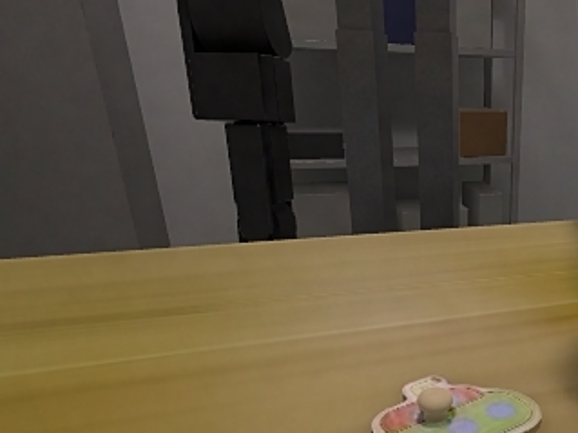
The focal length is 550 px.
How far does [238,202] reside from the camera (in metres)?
0.798

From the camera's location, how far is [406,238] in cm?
40.1

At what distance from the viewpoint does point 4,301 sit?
348 millimetres

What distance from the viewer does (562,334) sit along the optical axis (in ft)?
0.731

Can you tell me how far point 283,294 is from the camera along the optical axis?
1.034ft

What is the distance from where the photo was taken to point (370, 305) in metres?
0.286

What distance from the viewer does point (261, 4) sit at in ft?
2.444
